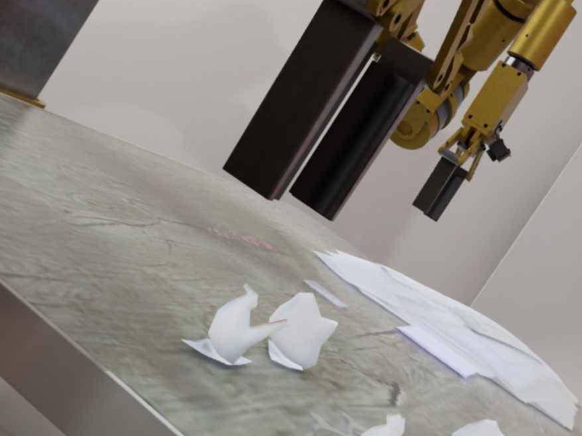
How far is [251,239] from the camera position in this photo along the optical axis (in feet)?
3.24

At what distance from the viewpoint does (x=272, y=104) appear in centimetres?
34.6

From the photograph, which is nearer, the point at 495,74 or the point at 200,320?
the point at 200,320

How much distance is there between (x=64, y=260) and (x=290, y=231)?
0.77 meters

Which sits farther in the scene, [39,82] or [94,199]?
[39,82]

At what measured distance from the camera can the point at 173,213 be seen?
2.768 feet

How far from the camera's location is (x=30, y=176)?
0.64m

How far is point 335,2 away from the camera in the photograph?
339 mm

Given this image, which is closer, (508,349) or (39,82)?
(39,82)

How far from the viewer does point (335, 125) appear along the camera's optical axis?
41.7 cm

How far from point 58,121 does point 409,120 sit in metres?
0.59

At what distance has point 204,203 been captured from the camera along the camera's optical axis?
1014 mm

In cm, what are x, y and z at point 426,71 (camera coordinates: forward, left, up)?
(41.4, -5.8, 6.2)

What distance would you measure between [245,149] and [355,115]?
0.08 meters

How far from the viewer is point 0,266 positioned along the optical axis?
43.6 centimetres

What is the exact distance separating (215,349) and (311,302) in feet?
0.32

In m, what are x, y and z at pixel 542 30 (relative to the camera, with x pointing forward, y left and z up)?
(1.255, -0.326, 0.243)
